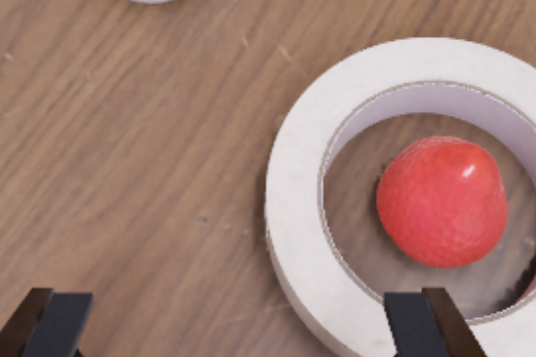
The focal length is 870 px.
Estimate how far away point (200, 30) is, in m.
0.331
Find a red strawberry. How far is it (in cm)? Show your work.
Position in the image: (422, 212)
Edges: (425, 138), (457, 266)
Apparent size = √((457 - 425)² + (266 - 138)²) = 132 px
Real size ≈ 4.2 cm
Distance from the camera = focal length × real size / apparent size = 870 × 4.2 / 132 = 27.7 cm
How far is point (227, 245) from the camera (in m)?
0.297
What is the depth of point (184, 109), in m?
0.318
